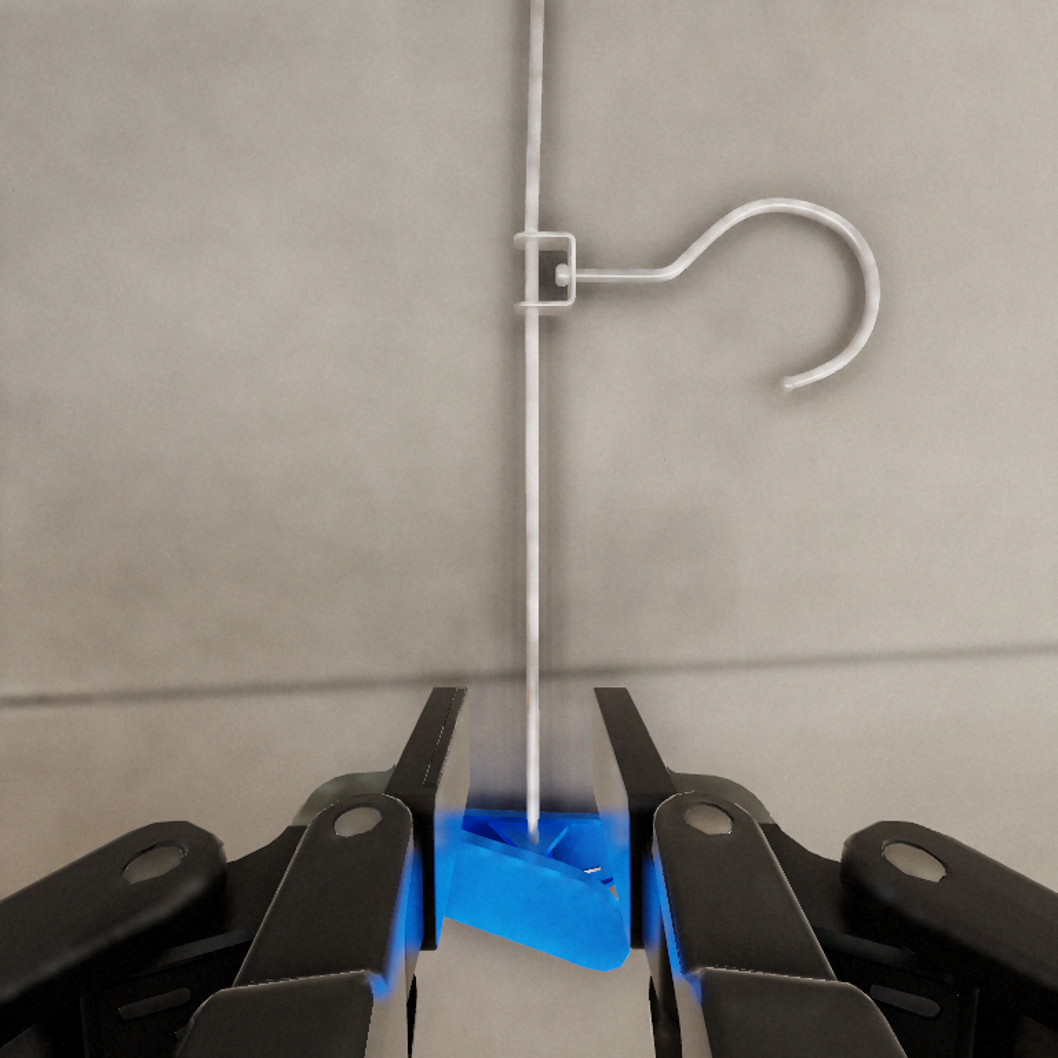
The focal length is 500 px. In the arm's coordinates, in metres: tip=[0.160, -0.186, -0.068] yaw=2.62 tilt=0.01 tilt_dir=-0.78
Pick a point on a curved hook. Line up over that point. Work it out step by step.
Curved hook: pixel (790, 204)
Going straight down, the gripper lands at: (532, 703)
Gap right in the image ≈ 0.057 m
Gap up in the image ≈ 0.112 m
Image right, in the arm's axes = (cos(yaw), sin(yaw)) = (cos(2.62), sin(2.62)) = (-0.867, 0.498)
Image up, in the arm's axes = (-sin(yaw), cos(yaw)) = (-0.498, -0.867)
Move = gap right × image right + gap up × image up = 0.057 × (-0.867, 0.498) + 0.112 × (-0.498, -0.867) = (-0.105, -0.069) m
Target = tip + move = (0.160, -0.186) + (-0.105, -0.069) = (0.055, -0.255) m
Length of the move = √((-0.105)² + (-0.069)²) = 0.126 m
Lined up before the move (within 0.02 m)? 0.126 ≥ 0.02, so no
